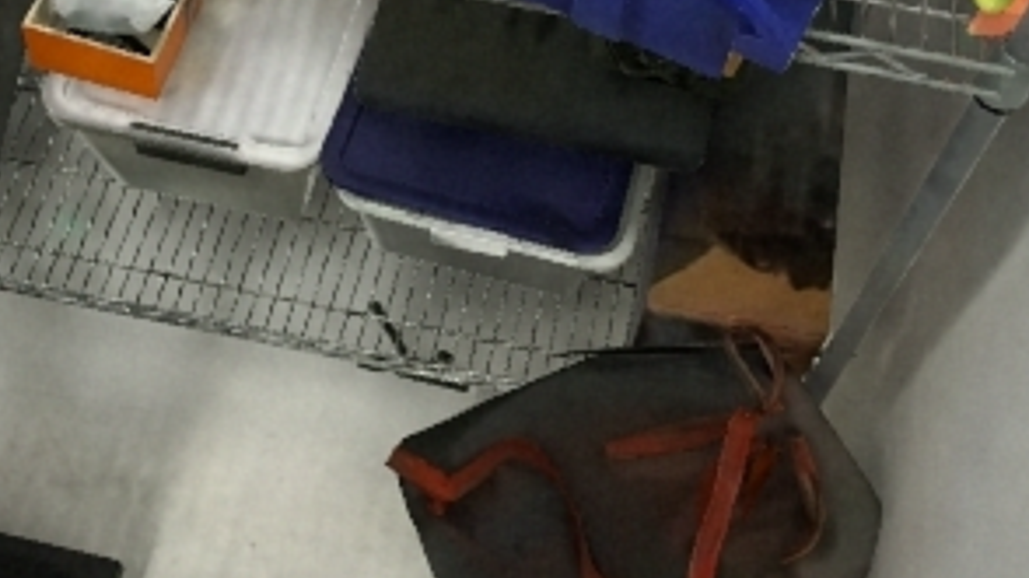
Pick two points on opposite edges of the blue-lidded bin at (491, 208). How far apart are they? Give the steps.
Real size ≈ 31.5 cm
Edge pixels: (326, 140), (633, 251)
Size in the image = √((633 − 326)² + (251 − 140)²) = 326 px
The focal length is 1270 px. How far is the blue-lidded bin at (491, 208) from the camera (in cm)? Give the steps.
Depth = focal length × real size ÷ size in the image = 1270 × 31.5 ÷ 326 = 122.7 cm
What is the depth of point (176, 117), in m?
1.249
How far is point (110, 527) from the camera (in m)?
1.373
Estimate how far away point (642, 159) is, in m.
1.235
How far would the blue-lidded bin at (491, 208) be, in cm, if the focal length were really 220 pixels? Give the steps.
Depth = focal length × real size ÷ size in the image = 220 × 31.5 ÷ 326 = 21.3 cm
